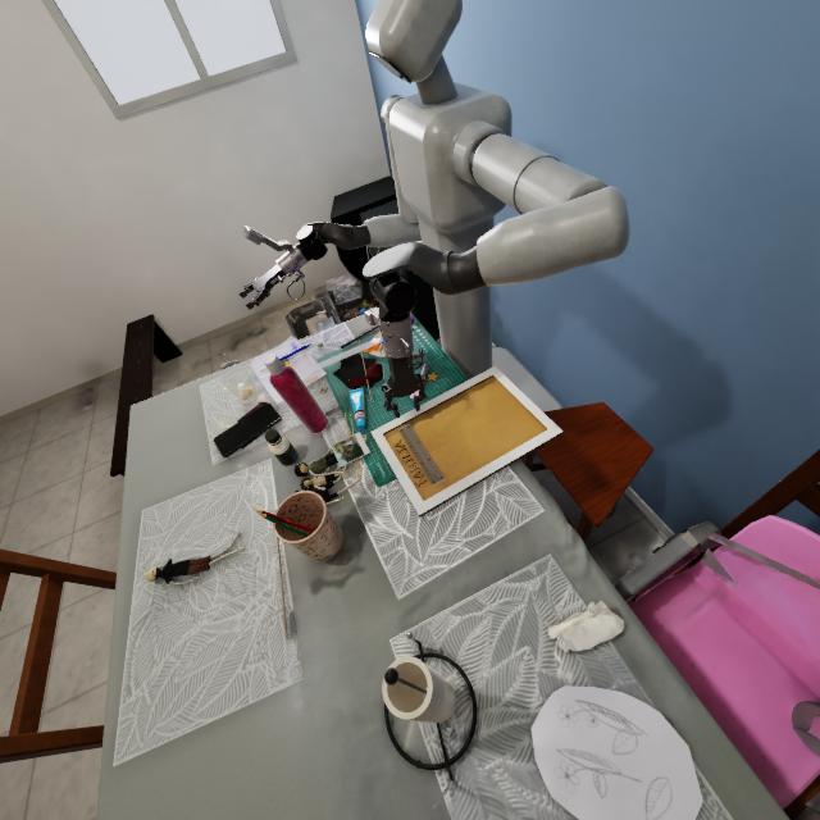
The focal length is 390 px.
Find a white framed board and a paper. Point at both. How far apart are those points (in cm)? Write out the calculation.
White framed board: pixel (475, 427), depth ≈ 84.4 cm
Paper: pixel (602, 752), depth ≈ 49.9 cm
Difference in the image plane ≈ 41.4 cm
Depth difference = 84.4 − 49.9 = 34.5 cm
Straight-line distance = √(difference in the image plane² + depth difference²) = √(41.4² + 34.5²) = 53.9 cm
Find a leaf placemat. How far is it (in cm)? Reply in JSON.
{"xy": [219, 665], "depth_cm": 64.8}
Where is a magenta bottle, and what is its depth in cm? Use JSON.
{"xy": [288, 381], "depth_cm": 78.1}
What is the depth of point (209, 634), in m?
0.68
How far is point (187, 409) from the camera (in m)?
1.06
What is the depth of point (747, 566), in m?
0.74
